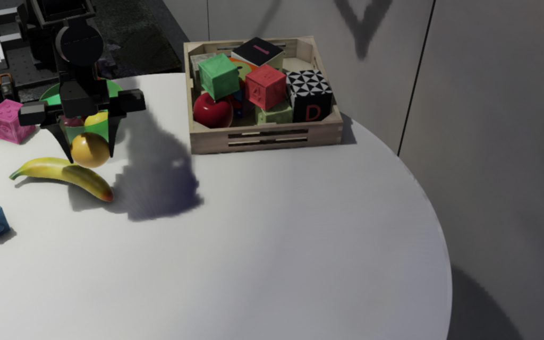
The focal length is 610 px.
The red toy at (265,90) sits 109.3 centimetres from the camera.
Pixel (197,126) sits 109.7 centimetres from the camera.
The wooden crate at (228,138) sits 110.4 centimetres from the camera.
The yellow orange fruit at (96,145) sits 94.5 centimetres from the camera.
